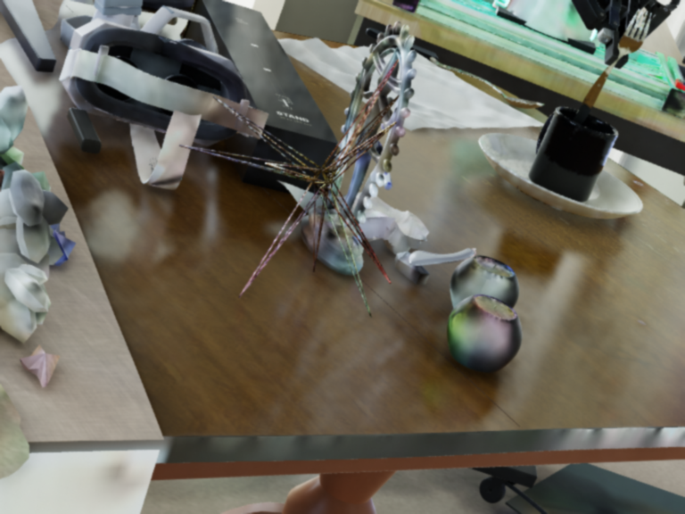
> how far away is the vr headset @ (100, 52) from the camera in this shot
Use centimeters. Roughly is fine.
~137 cm
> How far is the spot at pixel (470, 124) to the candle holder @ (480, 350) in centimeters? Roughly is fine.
~81 cm
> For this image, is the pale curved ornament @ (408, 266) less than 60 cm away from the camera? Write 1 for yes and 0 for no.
0
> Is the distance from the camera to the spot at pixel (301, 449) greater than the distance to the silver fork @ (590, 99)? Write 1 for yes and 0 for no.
0
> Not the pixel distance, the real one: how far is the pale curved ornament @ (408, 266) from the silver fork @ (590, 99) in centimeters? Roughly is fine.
~49 cm
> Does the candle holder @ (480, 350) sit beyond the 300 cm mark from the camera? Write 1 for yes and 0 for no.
0
